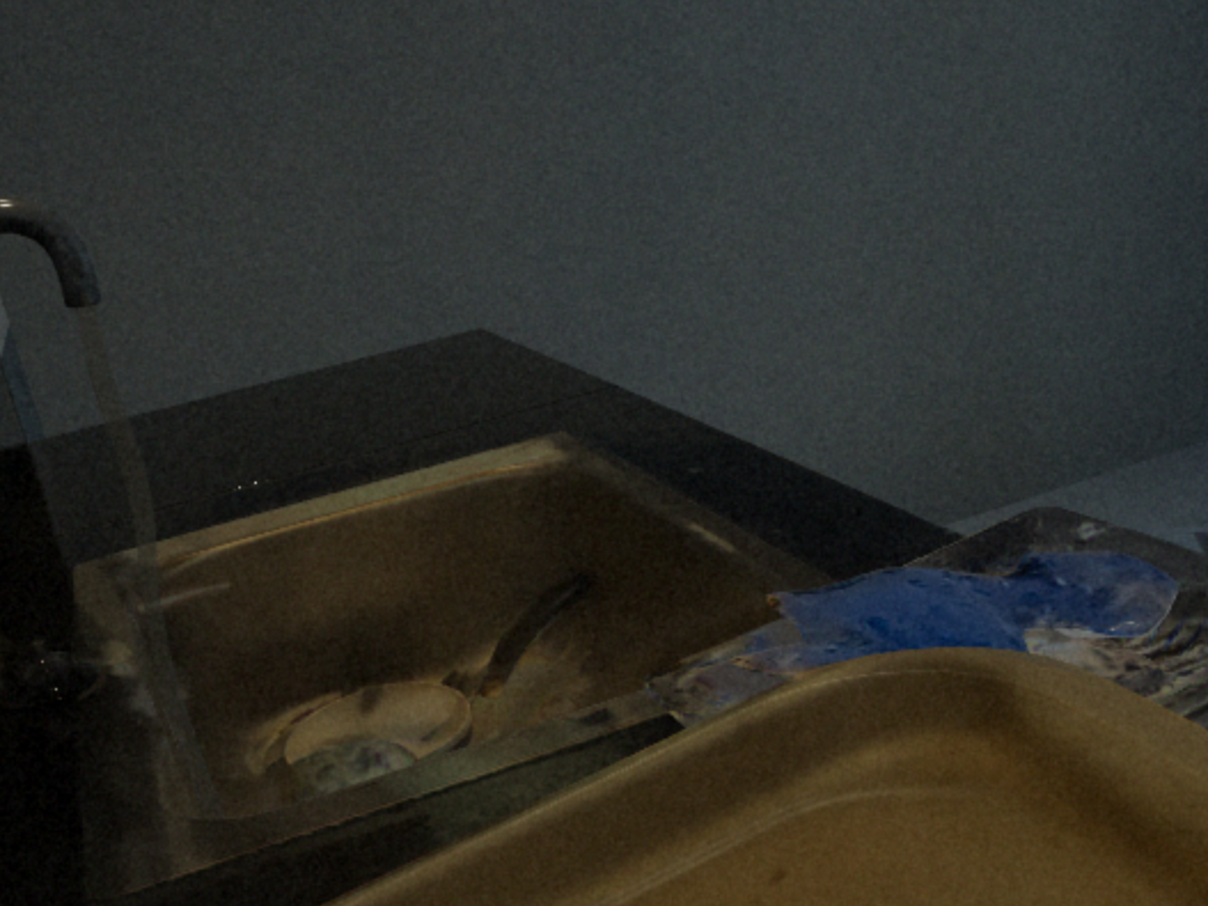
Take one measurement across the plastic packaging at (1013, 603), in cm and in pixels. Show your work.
True size ≈ 15.2 cm
Endpoints: (795, 627), (1177, 586)
Size in the image = √((1177 − 795)² + (627 − 586)²) = 384 px
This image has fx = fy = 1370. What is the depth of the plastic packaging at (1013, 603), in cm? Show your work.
Distance from the camera = focal length × true size ÷ size in the image = 1370 × 15.2 ÷ 384 = 54.2 cm
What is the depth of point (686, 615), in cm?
87.4
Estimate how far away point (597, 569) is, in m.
1.03
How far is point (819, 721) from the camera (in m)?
0.48
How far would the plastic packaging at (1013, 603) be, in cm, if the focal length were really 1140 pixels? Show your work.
Distance from the camera = focal length × true size ÷ size in the image = 1140 × 15.2 ÷ 384 = 45.1 cm
